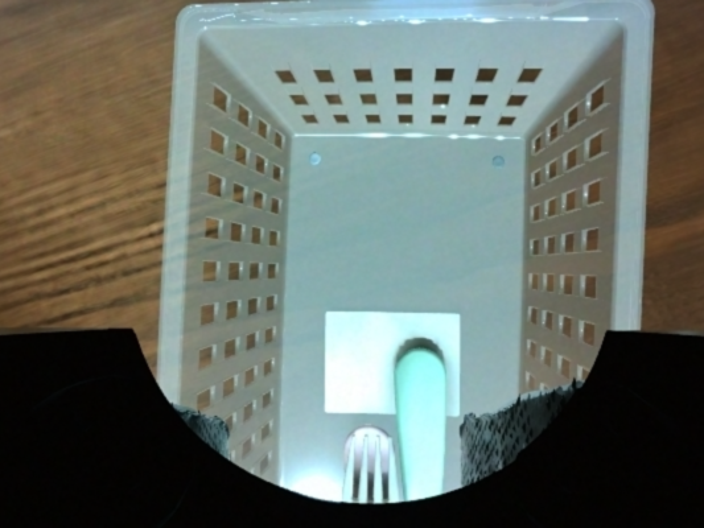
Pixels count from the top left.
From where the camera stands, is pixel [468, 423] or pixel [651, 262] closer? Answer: pixel [468, 423]
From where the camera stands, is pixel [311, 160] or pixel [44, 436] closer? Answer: pixel [44, 436]
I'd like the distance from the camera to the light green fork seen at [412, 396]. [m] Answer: 0.211
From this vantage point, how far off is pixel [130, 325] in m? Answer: 0.240
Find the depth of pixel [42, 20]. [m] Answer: 0.247
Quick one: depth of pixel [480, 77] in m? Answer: 0.219
